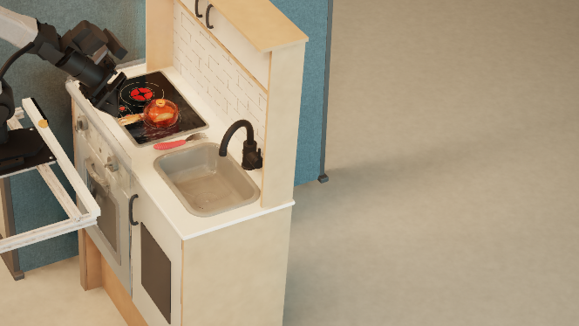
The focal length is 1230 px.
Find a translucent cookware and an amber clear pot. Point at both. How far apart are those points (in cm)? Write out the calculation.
Translucent cookware: at (163, 105), depth ≈ 296.8 cm
Amber clear pot: at (141, 115), depth ≈ 296.3 cm
Offset in the image plane ≈ 5.8 cm
Depth offset = 296.8 − 296.3 = 0.5 cm
Straight-line distance = √(offset in the image plane² + depth offset²) = √(5.8² + 0.5²) = 5.8 cm
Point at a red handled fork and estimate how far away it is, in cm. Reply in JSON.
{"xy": [162, 146], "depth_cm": 289.5}
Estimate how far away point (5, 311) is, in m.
3.393
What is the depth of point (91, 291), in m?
3.480
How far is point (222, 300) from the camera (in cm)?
286.1
